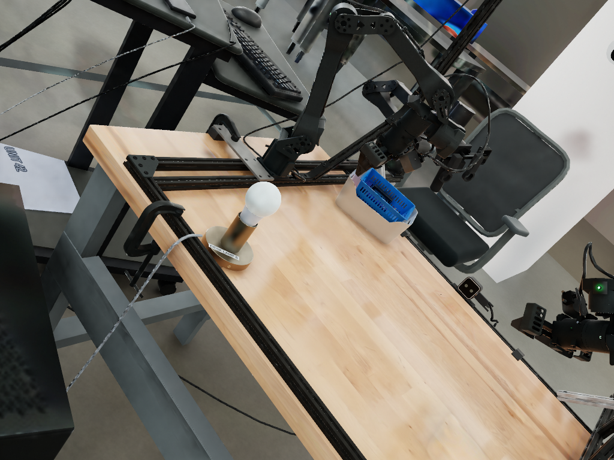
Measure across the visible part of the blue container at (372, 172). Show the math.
Real size ≈ 15.3 cm
Edges: (360, 178), (407, 219)
Apparent size = √((407 - 360)² + (219 - 178)²) = 62 px
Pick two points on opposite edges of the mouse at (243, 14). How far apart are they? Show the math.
Real size ≈ 11.3 cm
Edges: (232, 8), (261, 23)
Apparent size = √((261 - 232)² + (23 - 8)²) = 33 px
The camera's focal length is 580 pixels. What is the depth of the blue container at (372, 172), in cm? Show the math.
Distance from the camera = focal length · real size / apparent size = 580 · 15.3 / 62 = 143.1 cm
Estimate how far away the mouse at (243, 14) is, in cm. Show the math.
Distance from the camera = focal length · real size / apparent size = 580 · 11.3 / 33 = 198.6 cm
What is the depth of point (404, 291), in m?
1.32
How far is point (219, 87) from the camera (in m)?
1.58
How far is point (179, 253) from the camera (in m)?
0.98
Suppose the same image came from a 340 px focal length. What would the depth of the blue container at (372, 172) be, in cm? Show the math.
Distance from the camera = focal length · real size / apparent size = 340 · 15.3 / 62 = 83.9 cm
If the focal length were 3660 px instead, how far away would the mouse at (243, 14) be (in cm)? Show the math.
Distance from the camera = focal length · real size / apparent size = 3660 · 11.3 / 33 = 1253.3 cm
